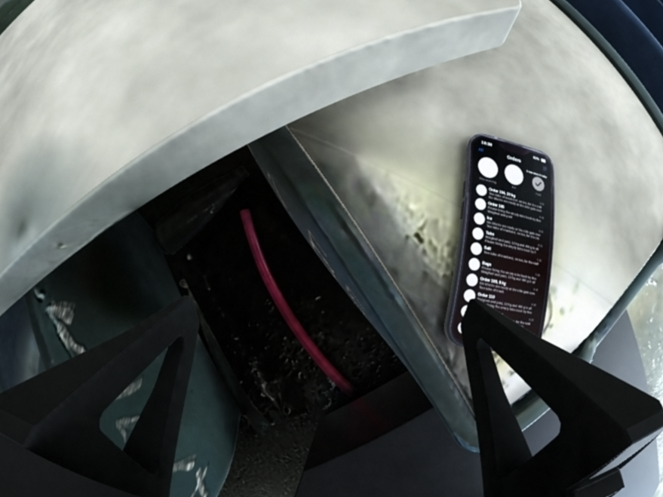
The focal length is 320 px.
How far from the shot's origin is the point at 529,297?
0.188m

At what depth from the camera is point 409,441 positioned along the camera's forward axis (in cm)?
35.8

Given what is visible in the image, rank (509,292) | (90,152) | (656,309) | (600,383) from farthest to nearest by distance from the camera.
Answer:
(656,309)
(509,292)
(90,152)
(600,383)

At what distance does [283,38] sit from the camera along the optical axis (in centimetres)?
12.0

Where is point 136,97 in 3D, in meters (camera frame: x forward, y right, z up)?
(0.122, -0.091, 0.073)

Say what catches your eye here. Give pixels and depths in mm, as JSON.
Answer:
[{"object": "pink cord", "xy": [323, 360], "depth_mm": 594}, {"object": "teal plastic crate", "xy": [374, 291], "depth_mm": 197}]

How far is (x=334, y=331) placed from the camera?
630mm

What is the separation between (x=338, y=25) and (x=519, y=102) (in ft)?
0.610

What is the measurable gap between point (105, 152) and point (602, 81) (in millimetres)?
421

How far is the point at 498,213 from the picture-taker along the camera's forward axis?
0.198 metres

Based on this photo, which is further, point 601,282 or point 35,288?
point 35,288

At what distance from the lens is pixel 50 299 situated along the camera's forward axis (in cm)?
23.9

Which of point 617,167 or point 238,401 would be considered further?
point 238,401

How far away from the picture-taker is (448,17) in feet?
0.385

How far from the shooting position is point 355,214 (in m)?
0.215

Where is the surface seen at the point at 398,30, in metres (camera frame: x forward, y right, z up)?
(0.117, 0.031, 0.095)

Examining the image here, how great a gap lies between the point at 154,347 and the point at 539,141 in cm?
28.2

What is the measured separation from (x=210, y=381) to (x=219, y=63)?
1.714 ft
